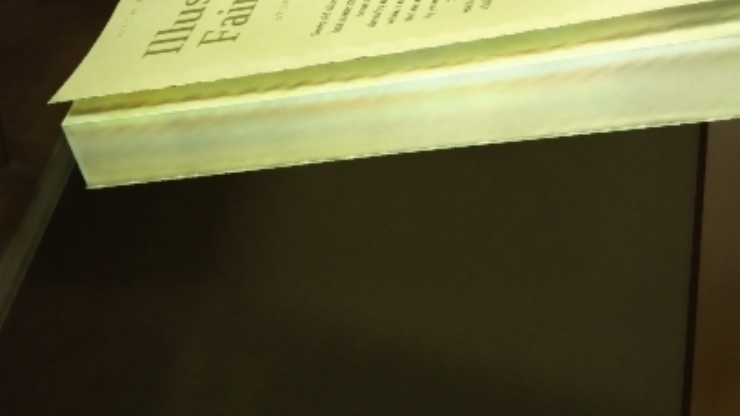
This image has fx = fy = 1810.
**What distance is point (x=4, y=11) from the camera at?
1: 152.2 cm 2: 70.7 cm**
2: 70.7 cm

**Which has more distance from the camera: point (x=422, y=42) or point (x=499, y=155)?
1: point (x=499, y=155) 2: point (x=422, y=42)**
1: point (x=499, y=155)

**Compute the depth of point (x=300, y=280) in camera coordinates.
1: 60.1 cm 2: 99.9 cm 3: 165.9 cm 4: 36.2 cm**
1: 60.1 cm

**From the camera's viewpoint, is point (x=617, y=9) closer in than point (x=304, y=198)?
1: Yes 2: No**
1: Yes

